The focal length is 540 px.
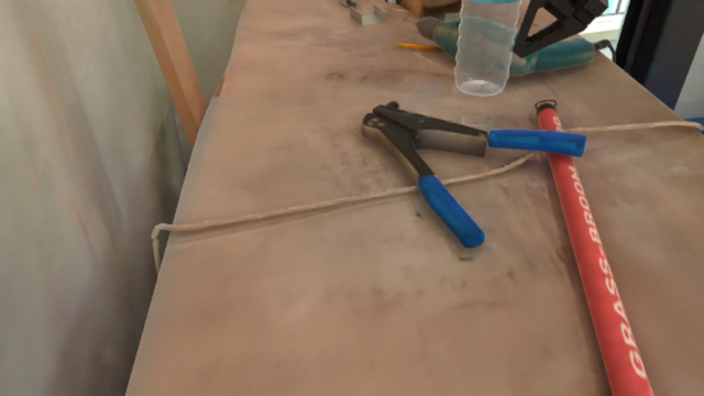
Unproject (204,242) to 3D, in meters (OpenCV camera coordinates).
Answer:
(-0.136, 0.041, 0.493)

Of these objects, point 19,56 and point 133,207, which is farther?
point 133,207

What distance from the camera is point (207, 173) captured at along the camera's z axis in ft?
1.93

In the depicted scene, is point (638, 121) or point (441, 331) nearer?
point (441, 331)

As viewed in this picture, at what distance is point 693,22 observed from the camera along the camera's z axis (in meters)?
1.02

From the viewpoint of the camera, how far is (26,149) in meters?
0.67

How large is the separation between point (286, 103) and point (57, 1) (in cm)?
41.9

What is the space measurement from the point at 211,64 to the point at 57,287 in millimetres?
1148

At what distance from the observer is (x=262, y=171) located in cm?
59.1

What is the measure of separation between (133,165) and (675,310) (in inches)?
42.21

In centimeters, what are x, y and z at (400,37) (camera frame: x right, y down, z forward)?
(8.6, -28.1, 94.0)

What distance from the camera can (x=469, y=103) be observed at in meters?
0.73

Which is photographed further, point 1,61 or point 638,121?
point 638,121

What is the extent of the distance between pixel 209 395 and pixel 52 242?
1.531 ft

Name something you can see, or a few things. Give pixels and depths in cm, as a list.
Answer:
- clear water bottle [486, 23]: 67.7 cm
- short silver channel [373, 19]: 102.3 cm
- blue handled rivet pliers [406, 124]: 62.3 cm
- straw broom [609, 334]: 37.6 cm

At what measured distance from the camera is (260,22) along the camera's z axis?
3.321 feet

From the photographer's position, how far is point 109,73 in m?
1.07

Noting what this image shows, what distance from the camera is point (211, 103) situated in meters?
0.73
